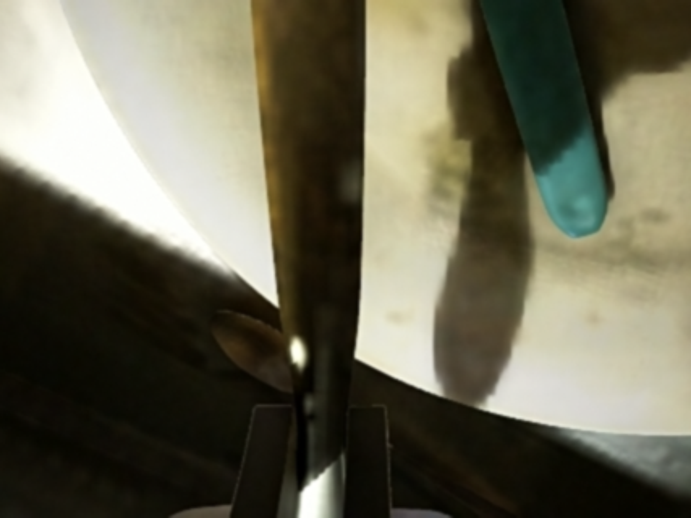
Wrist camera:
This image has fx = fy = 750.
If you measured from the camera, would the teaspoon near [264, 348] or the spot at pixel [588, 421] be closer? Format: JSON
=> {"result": "spot at pixel [588, 421]"}
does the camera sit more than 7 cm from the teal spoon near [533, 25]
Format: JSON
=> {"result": true}
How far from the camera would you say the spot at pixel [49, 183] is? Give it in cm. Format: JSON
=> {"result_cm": 22.7}
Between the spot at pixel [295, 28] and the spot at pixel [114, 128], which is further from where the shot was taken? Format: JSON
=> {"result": "spot at pixel [114, 128]"}
